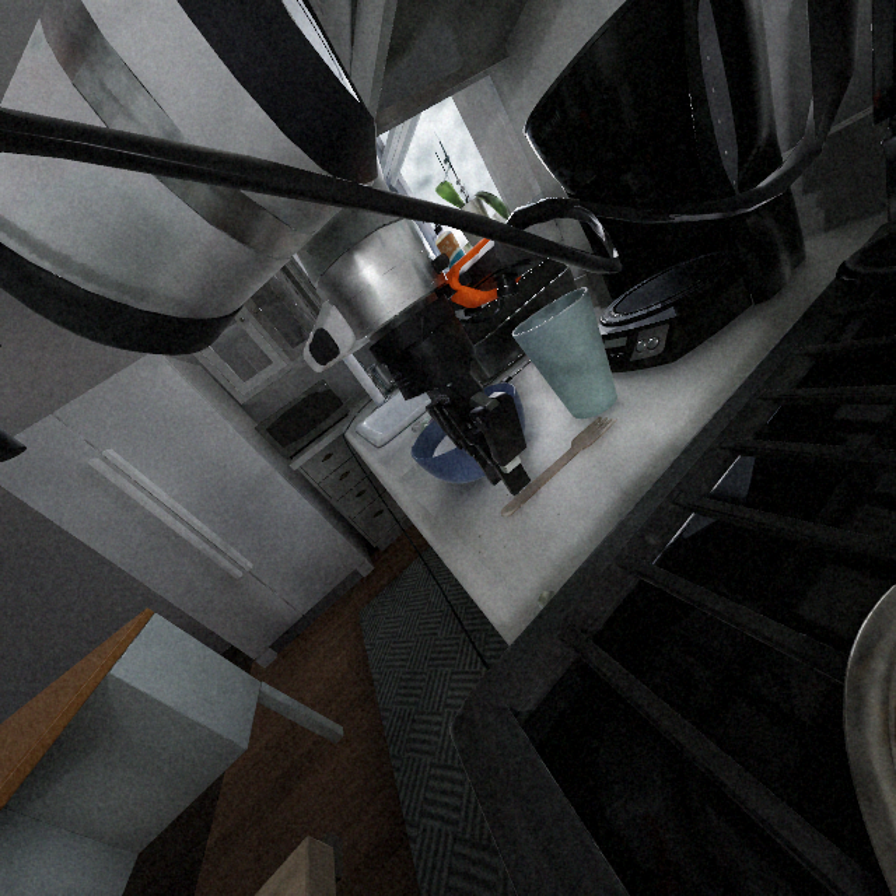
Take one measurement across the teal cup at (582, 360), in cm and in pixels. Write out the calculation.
Actual size ≈ 14.3 cm
Endpoints: (546, 306), (612, 405)
Size in the image = sqrt((612 - 546)^2 + (405 - 306)^2) = 119 px
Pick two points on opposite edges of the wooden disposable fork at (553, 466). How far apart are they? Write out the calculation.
Actual size ≈ 15.7 cm
Endpoints: (501, 512), (607, 419)
Size in the image = sqrt((607 - 501)^2 + (512 - 419)^2) = 141 px
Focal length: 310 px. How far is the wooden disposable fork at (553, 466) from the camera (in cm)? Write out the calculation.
Depth = focal length * actual size / size in the image = 310 * 15.7 / 141 = 34.5 cm
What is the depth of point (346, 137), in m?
0.131
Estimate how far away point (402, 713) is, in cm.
122.1
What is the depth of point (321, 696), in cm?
154.5
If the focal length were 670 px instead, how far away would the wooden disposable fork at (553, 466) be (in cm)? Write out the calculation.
Depth = focal length * actual size / size in the image = 670 * 15.7 / 141 = 74.6 cm
